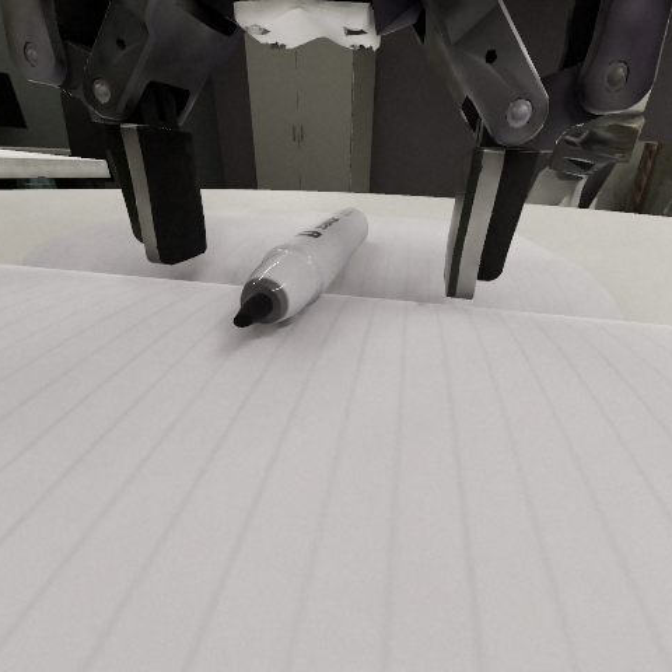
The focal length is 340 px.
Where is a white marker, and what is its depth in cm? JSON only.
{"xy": [273, 293], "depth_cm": 6.4}
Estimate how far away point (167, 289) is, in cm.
9.4
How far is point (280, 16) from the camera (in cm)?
7.6
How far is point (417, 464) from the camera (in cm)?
4.5
